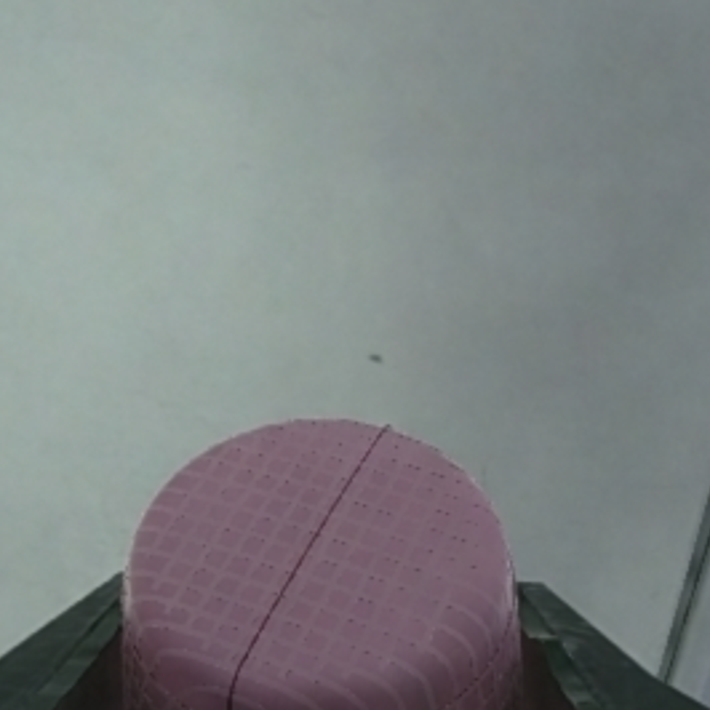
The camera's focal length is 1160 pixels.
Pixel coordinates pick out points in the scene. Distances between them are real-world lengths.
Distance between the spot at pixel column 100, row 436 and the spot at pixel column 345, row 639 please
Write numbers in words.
fifteen centimetres
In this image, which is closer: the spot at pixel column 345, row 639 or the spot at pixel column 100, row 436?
the spot at pixel column 345, row 639
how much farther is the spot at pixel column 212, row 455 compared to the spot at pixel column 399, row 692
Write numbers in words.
two centimetres
